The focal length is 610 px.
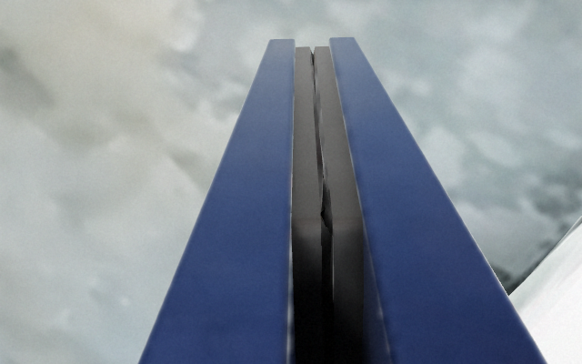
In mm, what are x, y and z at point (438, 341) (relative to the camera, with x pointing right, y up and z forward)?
(7, -7, 28)

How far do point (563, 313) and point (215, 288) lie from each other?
0.313 feet

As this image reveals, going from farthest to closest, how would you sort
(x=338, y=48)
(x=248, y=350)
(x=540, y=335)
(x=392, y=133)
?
(x=540, y=335), (x=338, y=48), (x=392, y=133), (x=248, y=350)

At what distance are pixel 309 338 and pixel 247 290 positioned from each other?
0.041 ft

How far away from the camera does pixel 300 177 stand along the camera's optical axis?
1.80 inches

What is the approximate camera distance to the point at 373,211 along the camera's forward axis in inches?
1.54

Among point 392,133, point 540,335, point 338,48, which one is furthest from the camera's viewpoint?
point 540,335

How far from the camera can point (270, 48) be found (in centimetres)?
8.0

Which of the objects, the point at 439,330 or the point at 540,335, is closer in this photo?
the point at 439,330

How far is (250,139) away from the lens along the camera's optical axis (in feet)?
0.167

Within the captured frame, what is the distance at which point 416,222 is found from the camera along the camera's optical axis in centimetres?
3.8

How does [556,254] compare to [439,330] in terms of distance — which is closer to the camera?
[439,330]

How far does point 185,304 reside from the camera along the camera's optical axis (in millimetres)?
31

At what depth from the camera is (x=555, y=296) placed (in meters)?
0.112

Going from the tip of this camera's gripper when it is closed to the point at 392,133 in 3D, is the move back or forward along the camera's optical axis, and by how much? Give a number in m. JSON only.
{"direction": "back", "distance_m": 0.039}

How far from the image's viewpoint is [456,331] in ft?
0.093

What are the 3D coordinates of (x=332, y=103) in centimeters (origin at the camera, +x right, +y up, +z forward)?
(0.4, 0.8, 6.1)

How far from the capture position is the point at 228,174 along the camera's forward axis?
45 millimetres

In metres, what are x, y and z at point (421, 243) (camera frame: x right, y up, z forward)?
(0.008, -0.004, 0.035)

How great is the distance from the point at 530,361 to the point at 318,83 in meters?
0.046

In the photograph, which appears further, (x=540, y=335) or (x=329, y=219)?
(x=540, y=335)

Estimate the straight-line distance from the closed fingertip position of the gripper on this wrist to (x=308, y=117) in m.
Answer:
0.032

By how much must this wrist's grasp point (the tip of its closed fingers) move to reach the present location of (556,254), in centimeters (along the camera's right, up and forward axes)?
(5.1, -2.3, 3.5)

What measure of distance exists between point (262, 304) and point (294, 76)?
42 mm
